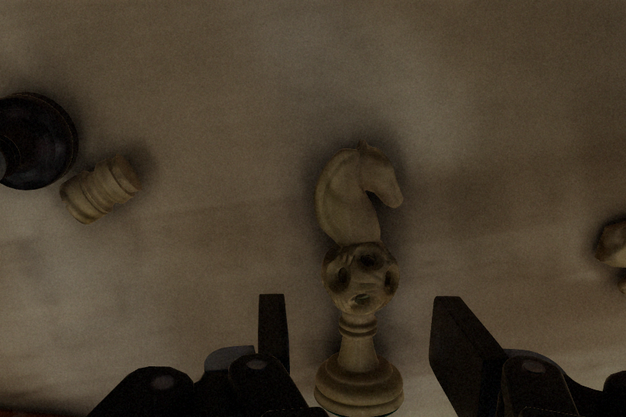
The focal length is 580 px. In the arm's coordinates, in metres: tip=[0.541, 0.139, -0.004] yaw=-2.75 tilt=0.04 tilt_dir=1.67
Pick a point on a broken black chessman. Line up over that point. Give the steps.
Broken black chessman: at (47, 142)
Spot straight below the gripper: (347, 297)
Gap right in the picture ≈ -0.093 m
Gap up in the picture ≈ 0.045 m
Picture right, in the arm's axes = (cos(yaw), sin(yaw)) = (cos(-2.75), sin(-2.75)) = (-0.924, -0.382)
Picture up, in the arm's axes = (-sin(yaw), cos(yaw)) = (0.382, -0.924)
Move = gap right * picture right + gap up * picture up = -0.093 * (-0.924, -0.382) + 0.045 * (0.382, -0.924) = (0.103, -0.006) m
Target = tip + move = (0.541, 0.139) + (0.103, -0.006) = (0.644, 0.133) m
Length of the move = sqrt(0.103^2 + (-0.006)^2) = 0.103 m
Lined up to begin with (within 0.02 m)? 0.103 >= 0.02, so no
